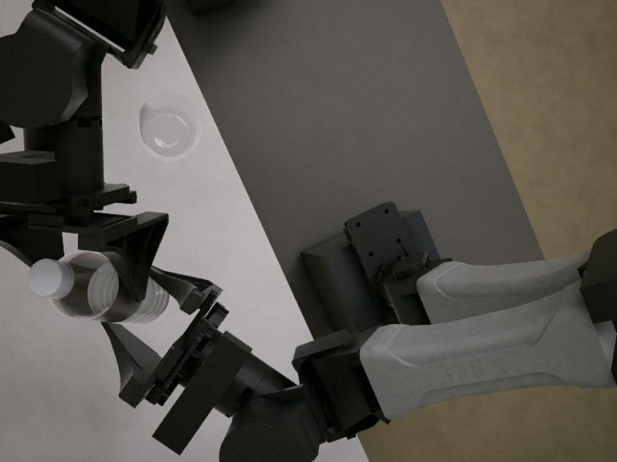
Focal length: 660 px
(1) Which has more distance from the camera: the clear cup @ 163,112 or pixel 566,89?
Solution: pixel 566,89
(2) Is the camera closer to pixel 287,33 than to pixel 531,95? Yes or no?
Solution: yes
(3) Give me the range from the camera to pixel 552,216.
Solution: 1.73 metres
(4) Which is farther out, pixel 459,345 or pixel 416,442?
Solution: pixel 416,442
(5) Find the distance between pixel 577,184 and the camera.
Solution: 1.75 metres
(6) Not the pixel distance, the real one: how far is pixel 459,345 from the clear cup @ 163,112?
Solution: 0.44 metres
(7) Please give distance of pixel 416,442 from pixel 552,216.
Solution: 0.69 metres
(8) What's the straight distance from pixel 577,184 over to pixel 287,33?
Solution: 1.12 metres
